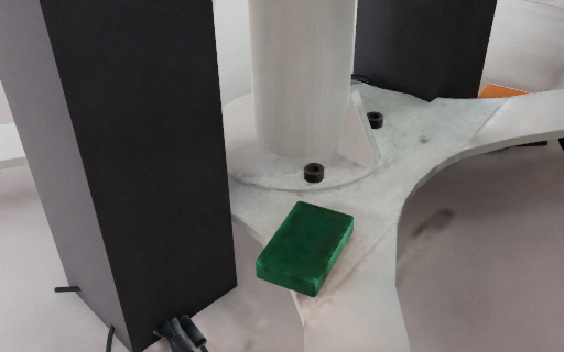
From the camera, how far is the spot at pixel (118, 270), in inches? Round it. 21
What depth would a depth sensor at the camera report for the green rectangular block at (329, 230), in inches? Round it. 23
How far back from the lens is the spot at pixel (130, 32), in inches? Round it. 18
